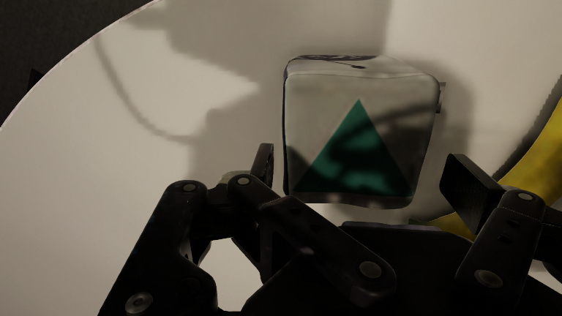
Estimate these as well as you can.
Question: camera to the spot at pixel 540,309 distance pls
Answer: I'd estimate 67 millimeters.

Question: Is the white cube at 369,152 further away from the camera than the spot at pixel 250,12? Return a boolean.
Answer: False

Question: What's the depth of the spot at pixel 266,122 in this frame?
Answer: The spot at pixel 266,122 sits about 243 millimeters away.

